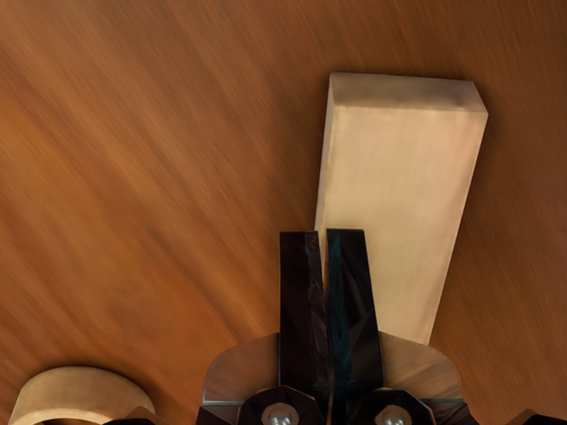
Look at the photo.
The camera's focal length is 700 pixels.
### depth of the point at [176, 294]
Somewhere near 18.3 cm.

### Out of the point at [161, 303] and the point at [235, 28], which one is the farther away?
The point at [161, 303], it's more distant.

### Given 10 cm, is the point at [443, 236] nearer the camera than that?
no

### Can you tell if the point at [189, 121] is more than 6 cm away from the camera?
yes

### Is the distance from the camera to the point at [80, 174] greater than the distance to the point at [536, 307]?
no

